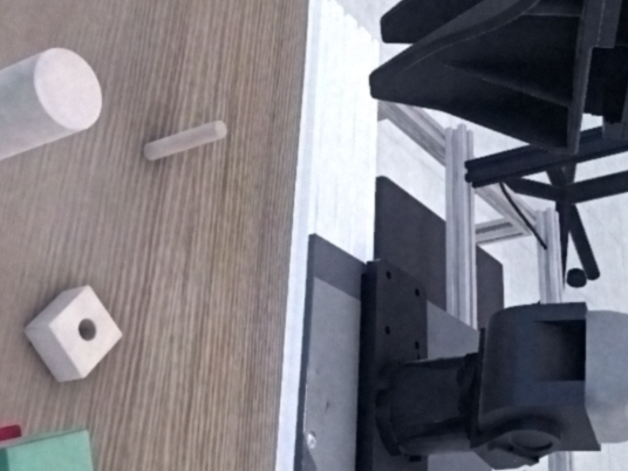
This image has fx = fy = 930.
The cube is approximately 33 mm in width.
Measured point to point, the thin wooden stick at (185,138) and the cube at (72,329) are 116 mm apart.
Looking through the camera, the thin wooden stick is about 463 mm away.
